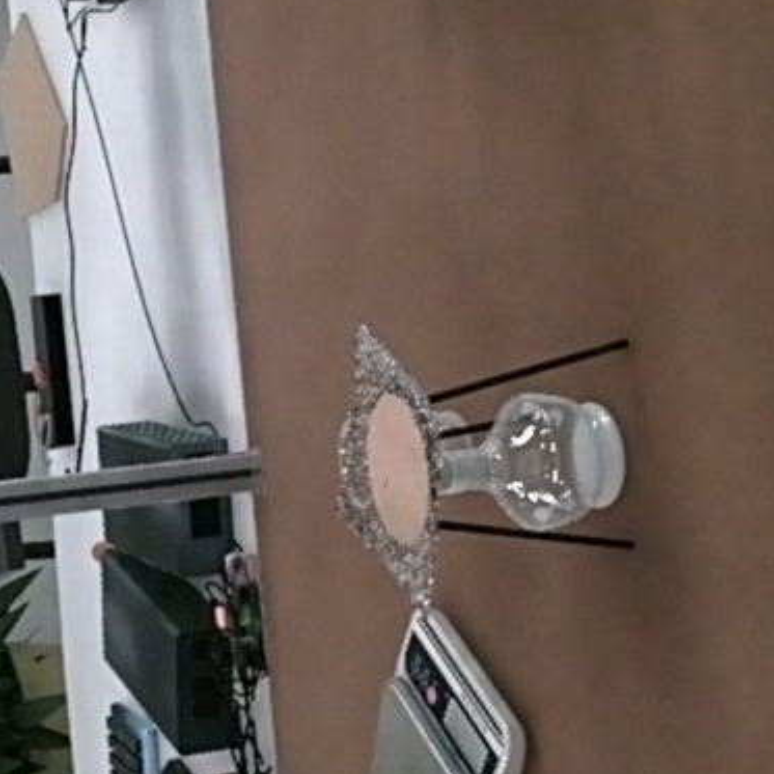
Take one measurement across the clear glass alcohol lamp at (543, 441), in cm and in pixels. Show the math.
True span ~ 7.1 cm
Edge pixels: (510, 515), (564, 398)
Apparent span = sqrt((564 - 510)**2 + (515 - 398)**2) = 129 px
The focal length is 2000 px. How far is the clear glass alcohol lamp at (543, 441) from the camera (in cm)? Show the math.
Depth = focal length * true span / apparent span = 2000 * 7.1 / 129 = 110.1 cm
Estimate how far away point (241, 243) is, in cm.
167.1
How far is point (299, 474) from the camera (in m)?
1.587
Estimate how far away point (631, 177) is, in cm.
107.5
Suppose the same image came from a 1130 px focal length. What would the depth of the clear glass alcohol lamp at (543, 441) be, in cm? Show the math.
Depth = focal length * true span / apparent span = 1130 * 7.1 / 129 = 62.2 cm
